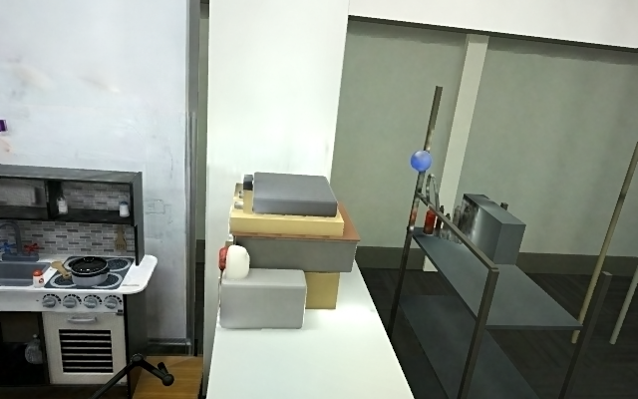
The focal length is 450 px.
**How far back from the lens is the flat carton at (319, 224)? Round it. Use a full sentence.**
Measured from the camera, the flat carton at (319, 224) is 1.2 m away.

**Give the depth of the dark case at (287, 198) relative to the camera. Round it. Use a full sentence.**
The dark case at (287, 198) lies at roughly 1.2 m from the camera.

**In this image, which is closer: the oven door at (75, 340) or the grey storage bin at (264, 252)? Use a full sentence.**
Of the oven door at (75, 340) and the grey storage bin at (264, 252), the shallower in depth is the grey storage bin.

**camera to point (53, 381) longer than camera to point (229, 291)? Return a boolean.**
True

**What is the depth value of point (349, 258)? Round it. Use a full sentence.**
The estimated depth of point (349, 258) from the camera is 1.3 m.

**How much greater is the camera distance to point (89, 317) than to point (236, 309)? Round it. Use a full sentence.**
The camera's distance to point (89, 317) is greater than its distance to point (236, 309) by 0.5 m.

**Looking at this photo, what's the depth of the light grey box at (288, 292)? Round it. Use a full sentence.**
The distance from the camera to the light grey box at (288, 292) is 1.2 m.

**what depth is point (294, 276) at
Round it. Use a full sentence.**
Judging by eye, point (294, 276) is 1.2 m from the camera.

